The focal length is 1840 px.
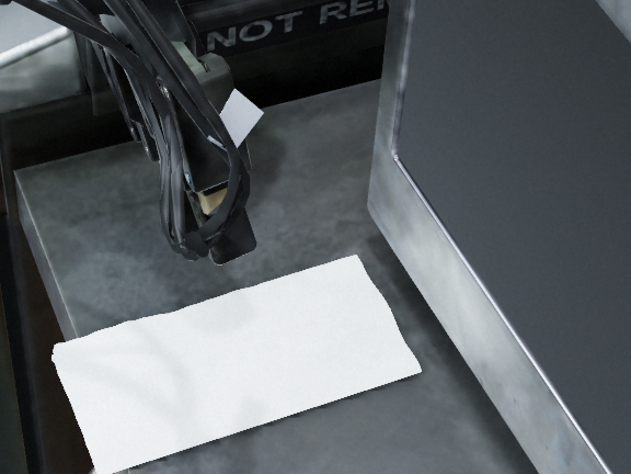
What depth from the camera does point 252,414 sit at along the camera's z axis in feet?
2.759

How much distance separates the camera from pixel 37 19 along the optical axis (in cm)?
89.4

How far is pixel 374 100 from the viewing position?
974mm

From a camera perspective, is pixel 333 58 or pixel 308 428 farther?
pixel 333 58

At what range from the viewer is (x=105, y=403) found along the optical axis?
2.738ft

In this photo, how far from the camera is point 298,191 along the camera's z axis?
0.931m

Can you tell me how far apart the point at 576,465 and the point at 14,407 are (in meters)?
0.445

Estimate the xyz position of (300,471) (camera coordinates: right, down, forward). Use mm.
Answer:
(-7, 105, 826)

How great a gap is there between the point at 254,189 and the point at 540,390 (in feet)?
0.721

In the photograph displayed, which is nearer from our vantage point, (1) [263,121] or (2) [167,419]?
(2) [167,419]

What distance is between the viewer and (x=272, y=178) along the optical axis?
0.936 meters

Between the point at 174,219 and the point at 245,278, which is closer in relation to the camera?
the point at 174,219

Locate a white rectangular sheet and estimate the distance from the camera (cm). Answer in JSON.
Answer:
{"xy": [181, 379], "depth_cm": 84.7}

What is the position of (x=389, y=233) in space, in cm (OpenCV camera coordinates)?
(3.5, -0.2, 87.6)

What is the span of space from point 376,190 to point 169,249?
0.356 feet

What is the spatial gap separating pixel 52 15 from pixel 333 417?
0.834 ft

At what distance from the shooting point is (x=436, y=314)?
0.854 m

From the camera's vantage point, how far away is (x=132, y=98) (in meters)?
0.828
